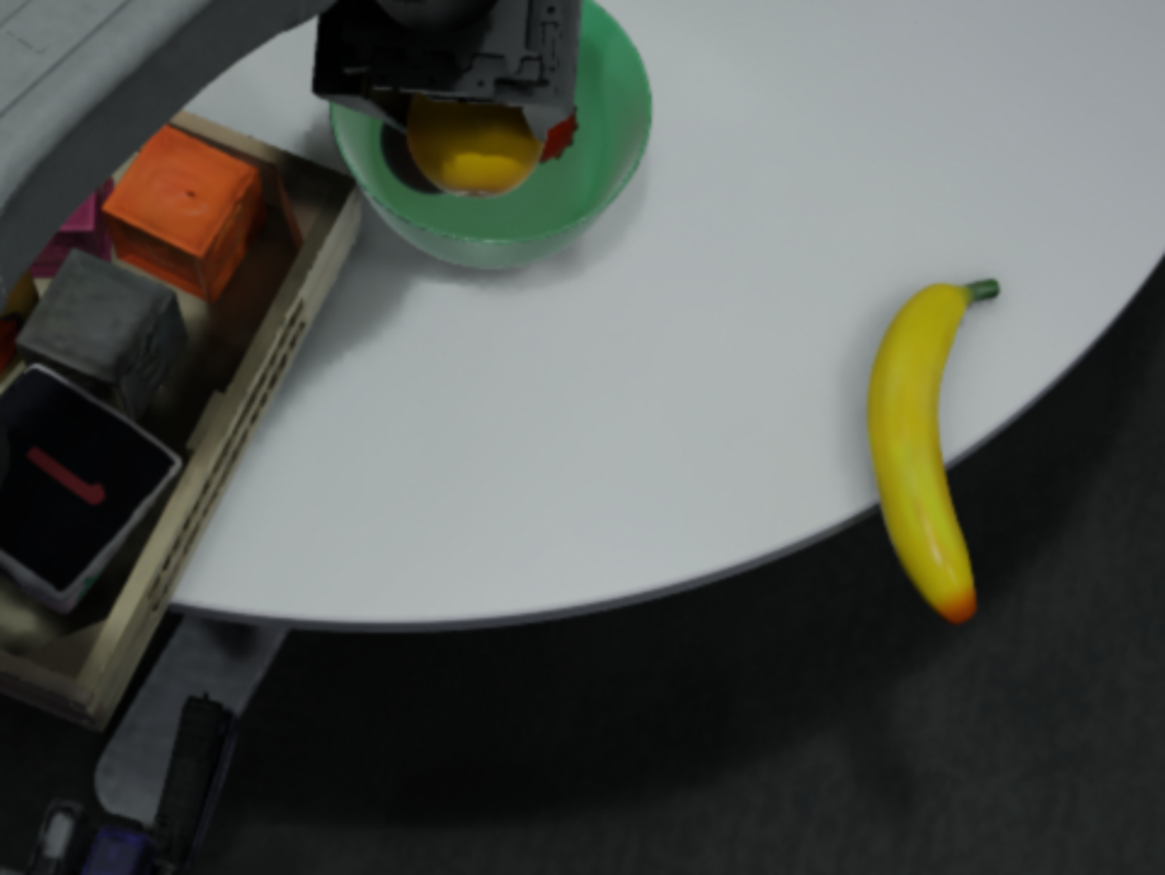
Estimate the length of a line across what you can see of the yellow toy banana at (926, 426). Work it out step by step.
Actual size ~ 15.7 cm
Endpoints: (915, 586), (937, 284)
Apparent size = sqrt((937 - 915)**2 + (586 - 284)**2) = 303 px
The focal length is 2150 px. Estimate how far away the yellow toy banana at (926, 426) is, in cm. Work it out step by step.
Distance from the camera = focal length * actual size / apparent size = 2150 * 15.7 / 303 = 111.4 cm
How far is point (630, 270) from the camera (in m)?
1.09
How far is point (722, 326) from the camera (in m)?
1.09
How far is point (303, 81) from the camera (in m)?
1.11
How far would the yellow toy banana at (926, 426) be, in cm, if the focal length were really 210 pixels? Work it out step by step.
Distance from the camera = focal length * actual size / apparent size = 210 * 15.7 / 303 = 10.9 cm
